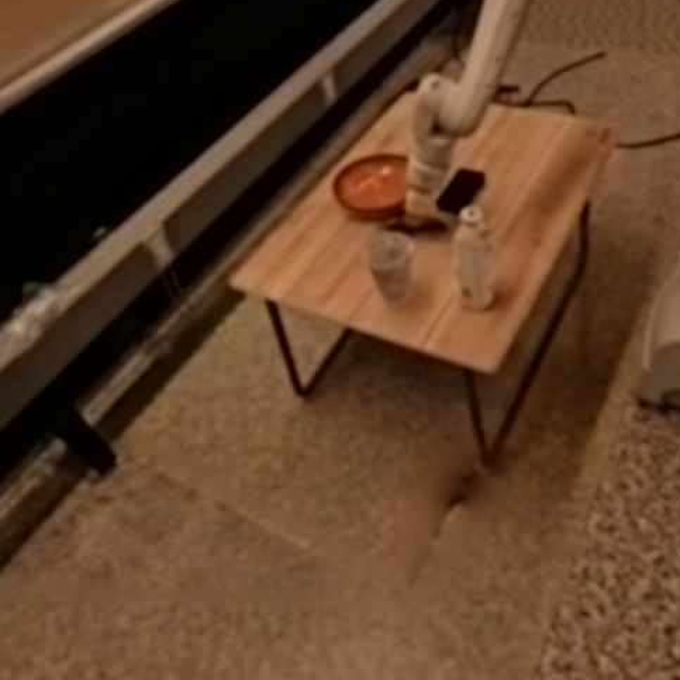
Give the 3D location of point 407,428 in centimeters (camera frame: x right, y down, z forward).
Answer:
(16.6, 21.6, 162.2)

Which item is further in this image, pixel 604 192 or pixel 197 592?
pixel 604 192

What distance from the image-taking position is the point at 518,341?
1728 mm

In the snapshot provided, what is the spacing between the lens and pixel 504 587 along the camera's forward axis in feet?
4.403

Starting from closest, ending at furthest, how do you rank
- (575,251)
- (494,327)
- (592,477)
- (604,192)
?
(494,327) < (592,477) < (575,251) < (604,192)

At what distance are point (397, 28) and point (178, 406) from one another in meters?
1.520

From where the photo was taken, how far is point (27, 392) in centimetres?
147.7

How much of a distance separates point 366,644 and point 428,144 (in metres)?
0.970

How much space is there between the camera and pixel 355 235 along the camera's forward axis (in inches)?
56.17

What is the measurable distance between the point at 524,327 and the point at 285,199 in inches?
40.04

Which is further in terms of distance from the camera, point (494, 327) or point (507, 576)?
point (507, 576)

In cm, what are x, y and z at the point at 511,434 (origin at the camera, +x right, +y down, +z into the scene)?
(40.7, 22.2, 155.7)

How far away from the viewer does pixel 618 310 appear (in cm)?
173.0

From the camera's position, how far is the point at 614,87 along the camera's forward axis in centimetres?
240.7

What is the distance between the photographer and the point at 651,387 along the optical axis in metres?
1.449

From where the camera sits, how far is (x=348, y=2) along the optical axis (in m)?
2.307

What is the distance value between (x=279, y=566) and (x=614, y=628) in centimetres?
68.1
